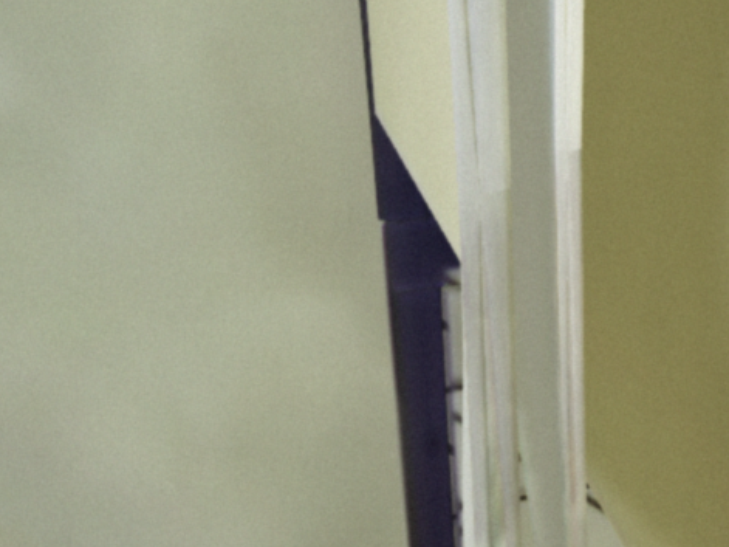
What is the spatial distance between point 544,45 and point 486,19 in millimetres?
13

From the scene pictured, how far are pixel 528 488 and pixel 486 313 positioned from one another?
14.4cm

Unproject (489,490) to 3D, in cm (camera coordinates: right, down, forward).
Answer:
(1.2, 2.1, 8.4)

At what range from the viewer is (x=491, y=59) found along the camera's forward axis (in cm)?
7.0

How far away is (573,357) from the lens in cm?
8.2

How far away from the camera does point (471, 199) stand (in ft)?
0.244

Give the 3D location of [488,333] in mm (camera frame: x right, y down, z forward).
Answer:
(11, 5, 79)

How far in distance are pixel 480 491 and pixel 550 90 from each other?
38 mm

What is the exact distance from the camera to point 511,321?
78mm

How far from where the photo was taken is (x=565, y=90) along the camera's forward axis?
7.2 centimetres

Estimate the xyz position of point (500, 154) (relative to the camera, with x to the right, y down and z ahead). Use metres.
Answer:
(0.011, -0.010, 0.073)

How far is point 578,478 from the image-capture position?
0.087 m

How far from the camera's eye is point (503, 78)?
7.1 cm

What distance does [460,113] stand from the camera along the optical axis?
7.2cm

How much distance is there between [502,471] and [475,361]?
0.012 m

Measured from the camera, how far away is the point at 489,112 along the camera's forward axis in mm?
72
